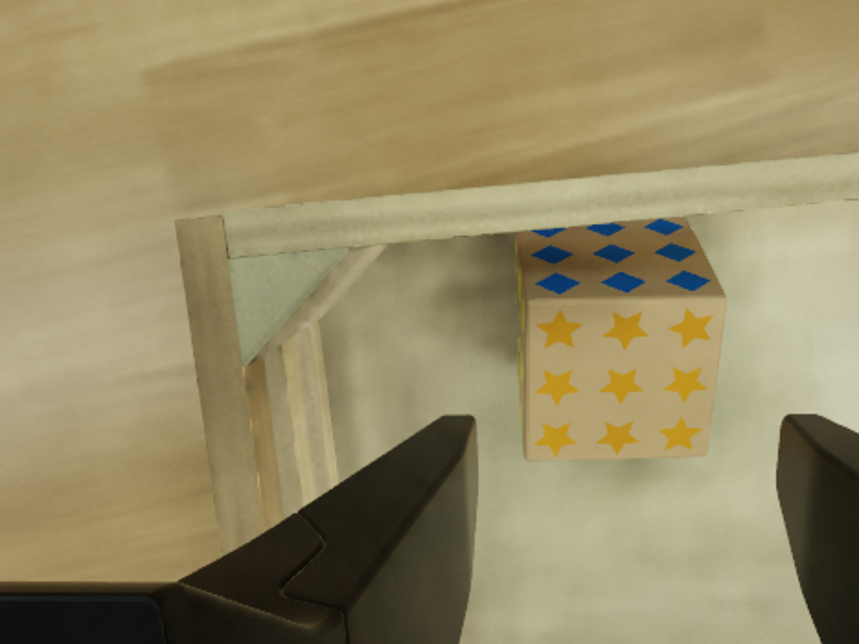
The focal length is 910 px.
Aligning the TCP with pixel (118, 172) requires a shift to the left.
Moving straight along its axis, the tool tip reaches the level of the small patterned cube after 2.6 centimetres.
In the gripper frame, the vertical correction needed to align with pixel (118, 172) is 2.3 centimetres up.
From where the picture was taken, pixel (118, 172) is about 16.8 centimetres away.
The side offset from the fingertips to the small patterned cube works out to 0.1 centimetres to the left.
